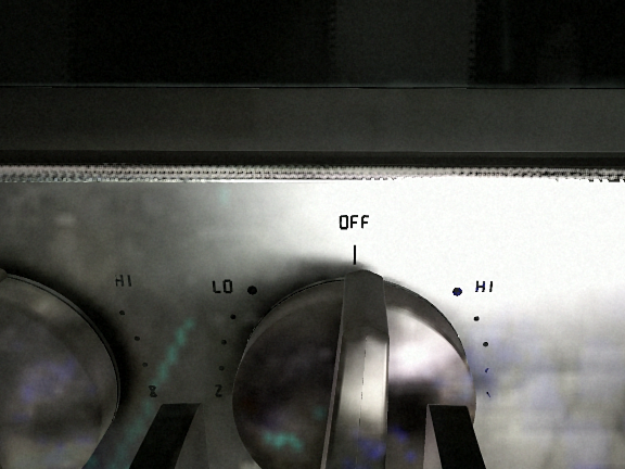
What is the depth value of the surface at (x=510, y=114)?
In camera coordinates, the surface at (x=510, y=114) has a depth of 4.7 inches.

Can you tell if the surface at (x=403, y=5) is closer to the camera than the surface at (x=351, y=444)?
no

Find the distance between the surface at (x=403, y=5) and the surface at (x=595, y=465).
The 3D distance between the surface at (x=403, y=5) and the surface at (x=595, y=465) comes to 4.6 inches.

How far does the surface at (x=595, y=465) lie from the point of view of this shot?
The surface at (x=595, y=465) appears at a camera distance of 5.4 inches.

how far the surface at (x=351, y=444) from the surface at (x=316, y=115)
In the real scene, the surface at (x=351, y=444) and the surface at (x=316, y=115) are separated by 2.6 inches, point to point.

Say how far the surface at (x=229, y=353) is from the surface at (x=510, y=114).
The surface at (x=229, y=353) and the surface at (x=510, y=114) are 3.2 inches apart.

